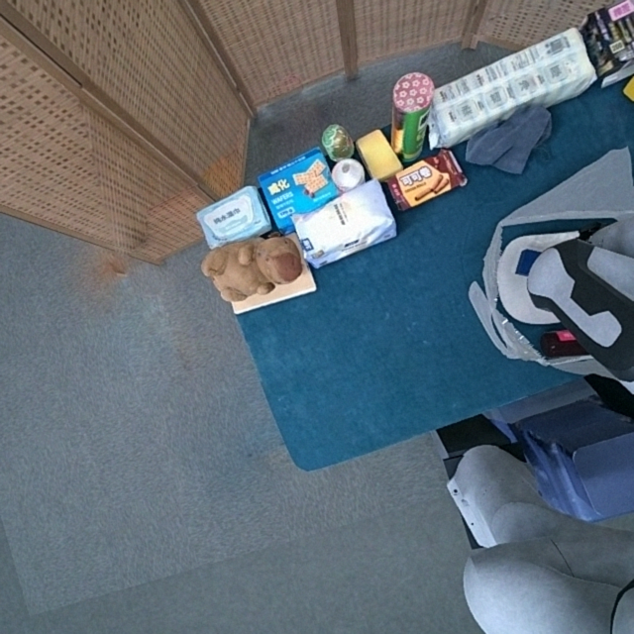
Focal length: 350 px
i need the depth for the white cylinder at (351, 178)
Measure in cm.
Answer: ~79.5 centimeters
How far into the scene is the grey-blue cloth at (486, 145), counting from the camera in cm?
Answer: ~79.0 centimeters
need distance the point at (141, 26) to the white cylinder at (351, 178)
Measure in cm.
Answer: ~73.7 centimeters
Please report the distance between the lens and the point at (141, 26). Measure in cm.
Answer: ~94.3 centimeters
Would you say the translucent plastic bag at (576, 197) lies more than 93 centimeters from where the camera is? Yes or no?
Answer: No
